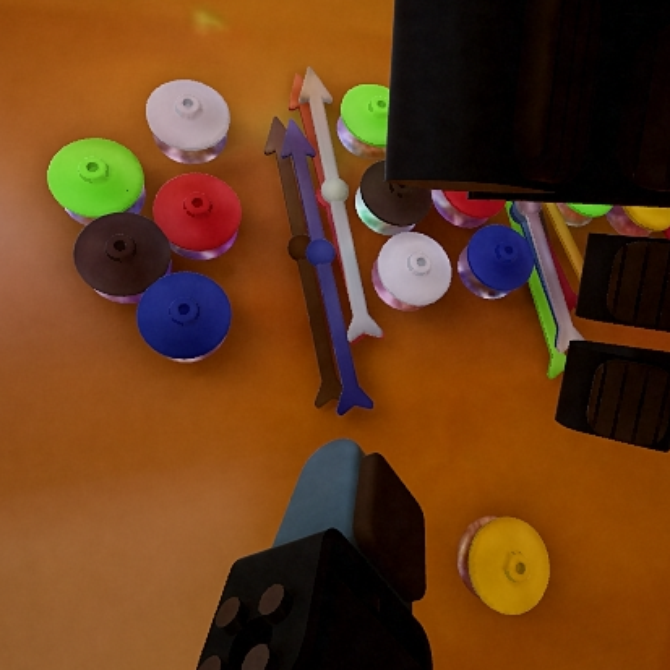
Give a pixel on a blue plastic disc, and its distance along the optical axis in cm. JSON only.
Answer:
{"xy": [482, 261], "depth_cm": 15.9}

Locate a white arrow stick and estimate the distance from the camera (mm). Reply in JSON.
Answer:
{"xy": [330, 193], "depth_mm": 158}

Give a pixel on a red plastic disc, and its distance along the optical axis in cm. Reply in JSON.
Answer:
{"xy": [205, 198], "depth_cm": 14.0}

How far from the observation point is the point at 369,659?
0.065 metres

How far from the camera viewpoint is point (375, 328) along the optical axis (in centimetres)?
15.2

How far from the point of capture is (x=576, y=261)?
0.559 feet

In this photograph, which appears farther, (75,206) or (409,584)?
(75,206)

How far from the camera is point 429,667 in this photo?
7.8 cm

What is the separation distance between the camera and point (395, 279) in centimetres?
15.1

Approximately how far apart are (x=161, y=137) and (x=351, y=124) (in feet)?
0.197

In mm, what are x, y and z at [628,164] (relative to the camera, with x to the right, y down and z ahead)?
(33, -19, 54)

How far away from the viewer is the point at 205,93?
0.151 m

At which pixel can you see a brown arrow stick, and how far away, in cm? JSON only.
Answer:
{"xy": [286, 171], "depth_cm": 16.1}

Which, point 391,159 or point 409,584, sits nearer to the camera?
point 391,159

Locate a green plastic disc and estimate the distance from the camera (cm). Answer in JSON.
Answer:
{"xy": [93, 180], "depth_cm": 13.5}

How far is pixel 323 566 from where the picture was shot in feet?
0.217

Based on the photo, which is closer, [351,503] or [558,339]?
[351,503]

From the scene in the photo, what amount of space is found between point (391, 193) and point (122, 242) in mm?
81

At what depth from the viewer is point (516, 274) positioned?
160mm

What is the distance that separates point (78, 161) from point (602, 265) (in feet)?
0.451

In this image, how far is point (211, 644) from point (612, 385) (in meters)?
0.091

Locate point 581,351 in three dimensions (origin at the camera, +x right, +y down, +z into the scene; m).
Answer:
(0.056, 0.004, 0.111)

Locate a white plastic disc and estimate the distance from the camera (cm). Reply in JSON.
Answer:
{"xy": [197, 128], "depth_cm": 14.7}
